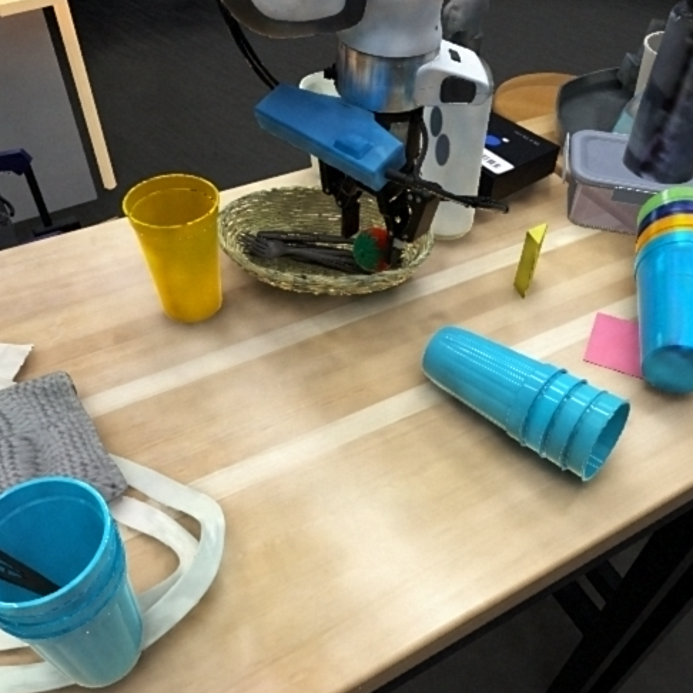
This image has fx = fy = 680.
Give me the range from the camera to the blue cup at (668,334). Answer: 60.3 centimetres
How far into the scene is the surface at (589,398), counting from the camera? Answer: 53.7 centimetres
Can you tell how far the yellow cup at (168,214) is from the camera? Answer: 68.1 centimetres
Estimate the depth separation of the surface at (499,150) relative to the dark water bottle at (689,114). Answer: 12.9 centimetres
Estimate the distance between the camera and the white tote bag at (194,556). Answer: 48.4 centimetres
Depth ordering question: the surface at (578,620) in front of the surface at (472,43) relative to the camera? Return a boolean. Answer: false
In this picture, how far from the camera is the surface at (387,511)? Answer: 55.1 centimetres
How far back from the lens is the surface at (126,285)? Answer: 73.9 centimetres
